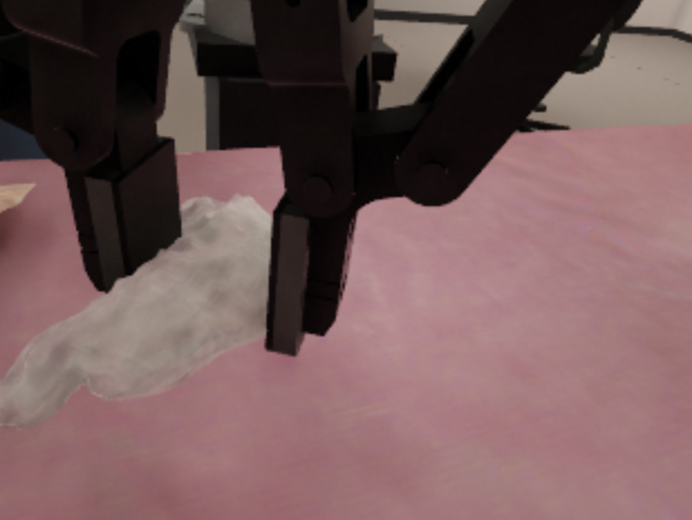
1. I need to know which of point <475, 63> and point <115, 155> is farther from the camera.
Point <115, 155>.
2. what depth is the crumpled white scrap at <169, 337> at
9.9 cm.
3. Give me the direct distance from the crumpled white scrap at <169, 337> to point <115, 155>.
3.5 cm.
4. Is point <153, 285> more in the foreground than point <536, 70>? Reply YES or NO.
NO.
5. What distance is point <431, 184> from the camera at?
8.1 cm.
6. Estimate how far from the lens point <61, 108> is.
8.7 cm.
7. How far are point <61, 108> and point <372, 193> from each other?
5.4 cm.
